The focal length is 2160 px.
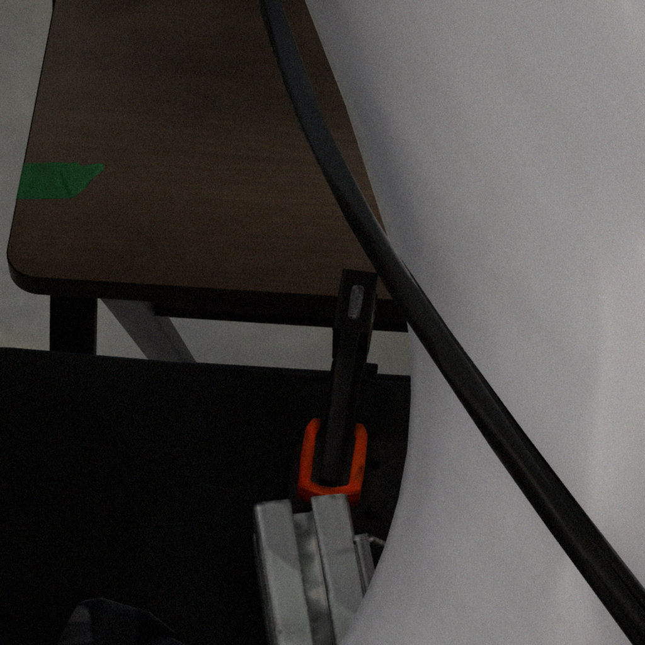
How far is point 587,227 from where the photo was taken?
435 millimetres

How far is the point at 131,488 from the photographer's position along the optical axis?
95.5cm

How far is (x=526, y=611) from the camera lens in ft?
1.38

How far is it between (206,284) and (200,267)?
0.01 metres

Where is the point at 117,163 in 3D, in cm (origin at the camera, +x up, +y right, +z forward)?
(8.1, -10.5, 110.7)

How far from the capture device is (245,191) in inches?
43.22

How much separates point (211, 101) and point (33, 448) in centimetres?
24.9

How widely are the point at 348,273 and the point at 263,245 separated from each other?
0.12 meters

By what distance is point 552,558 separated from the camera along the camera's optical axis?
16.61 inches

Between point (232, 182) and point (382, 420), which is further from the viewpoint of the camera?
point (232, 182)

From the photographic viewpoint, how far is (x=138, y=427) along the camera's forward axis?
0.97 m

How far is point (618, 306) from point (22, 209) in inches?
27.30

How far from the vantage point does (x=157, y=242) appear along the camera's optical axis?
1.08 m

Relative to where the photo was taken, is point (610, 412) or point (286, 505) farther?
point (286, 505)

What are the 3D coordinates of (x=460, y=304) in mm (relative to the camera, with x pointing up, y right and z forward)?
(4, 29, 452)

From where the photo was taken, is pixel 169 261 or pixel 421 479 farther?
pixel 169 261

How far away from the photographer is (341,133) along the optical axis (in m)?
1.12

